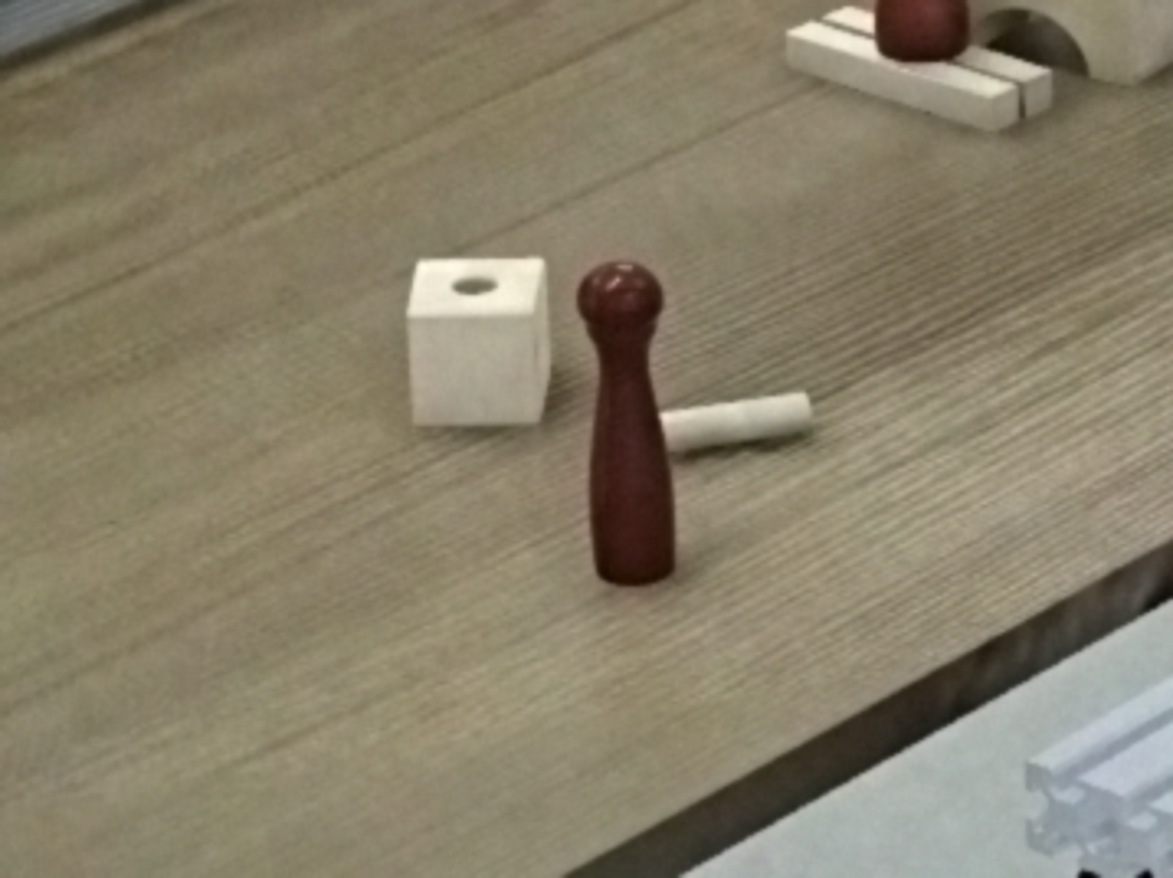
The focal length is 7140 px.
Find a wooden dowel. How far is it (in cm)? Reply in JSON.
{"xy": [692, 434], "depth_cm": 157.8}
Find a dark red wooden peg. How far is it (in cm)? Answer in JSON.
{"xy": [640, 460], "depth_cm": 150.9}
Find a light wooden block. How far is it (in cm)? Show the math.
Position in the image: (489, 362)
Opposite edges: (478, 259), (478, 425)
Apparent size = 425 − 259 = 166 px
True size ≈ 3.9 cm
Depth = focal length × true size ÷ apparent size = 7140 × 3.9 ÷ 166 = 167.7 cm
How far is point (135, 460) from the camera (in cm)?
158.5
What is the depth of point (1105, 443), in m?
1.581
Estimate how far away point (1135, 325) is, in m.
1.641
